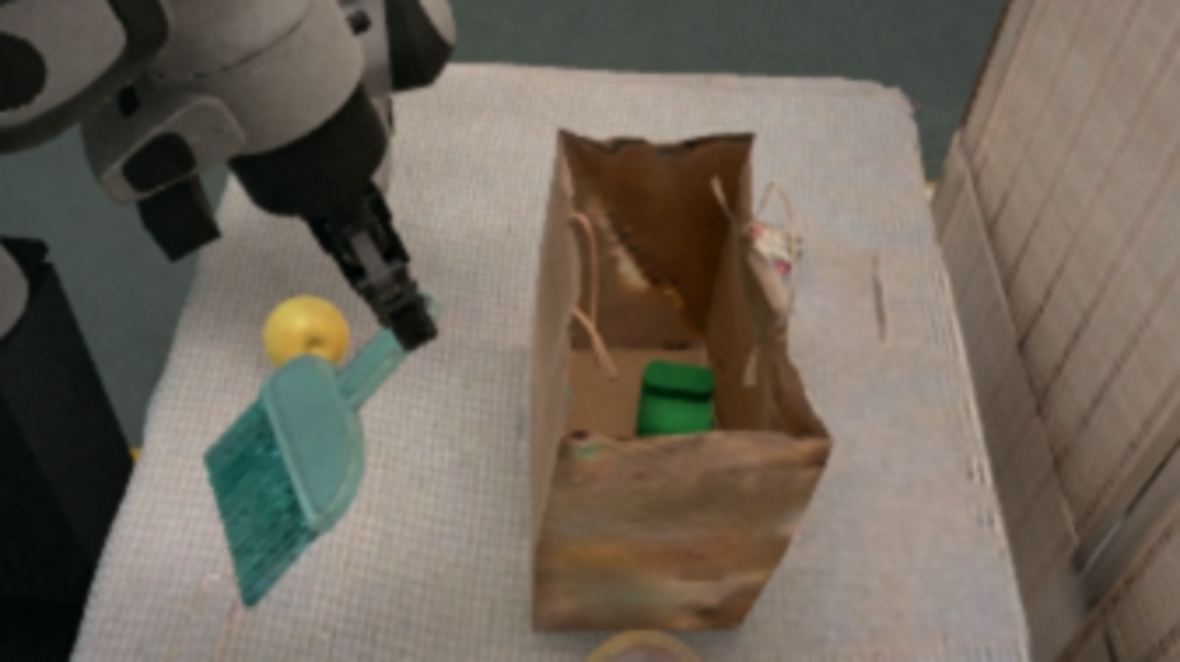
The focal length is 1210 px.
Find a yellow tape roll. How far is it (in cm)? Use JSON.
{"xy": [614, 653], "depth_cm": 88.4}
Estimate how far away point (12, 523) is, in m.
1.29
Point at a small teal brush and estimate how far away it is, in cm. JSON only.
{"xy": [309, 450], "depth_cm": 69.3}
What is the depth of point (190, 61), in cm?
49.8
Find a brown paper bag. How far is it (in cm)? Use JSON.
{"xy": [607, 527], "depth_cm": 81.5}
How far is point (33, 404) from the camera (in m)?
1.17
